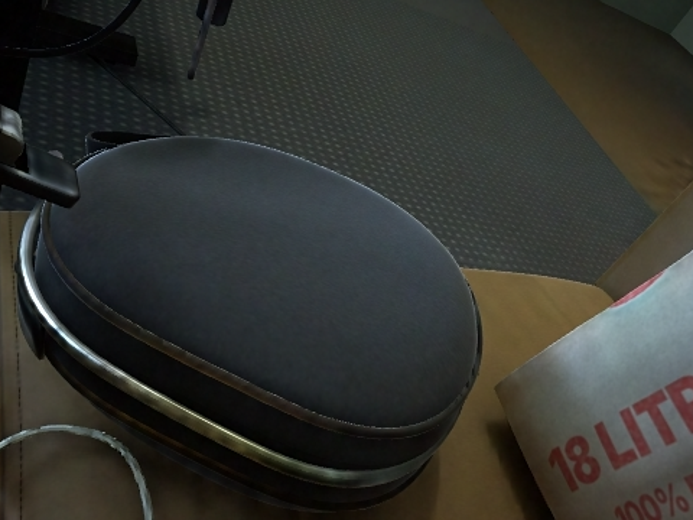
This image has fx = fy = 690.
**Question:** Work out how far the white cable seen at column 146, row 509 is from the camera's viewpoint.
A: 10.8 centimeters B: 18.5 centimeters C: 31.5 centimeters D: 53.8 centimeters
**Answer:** C

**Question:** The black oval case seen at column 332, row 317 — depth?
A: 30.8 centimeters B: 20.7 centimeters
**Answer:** A

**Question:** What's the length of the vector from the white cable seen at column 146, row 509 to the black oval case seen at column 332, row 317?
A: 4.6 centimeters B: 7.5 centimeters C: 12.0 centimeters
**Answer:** C

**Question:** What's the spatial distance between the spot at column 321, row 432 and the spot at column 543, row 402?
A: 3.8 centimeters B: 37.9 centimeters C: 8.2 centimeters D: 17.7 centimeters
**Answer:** D

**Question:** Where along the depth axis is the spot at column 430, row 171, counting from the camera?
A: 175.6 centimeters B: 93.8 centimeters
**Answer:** A

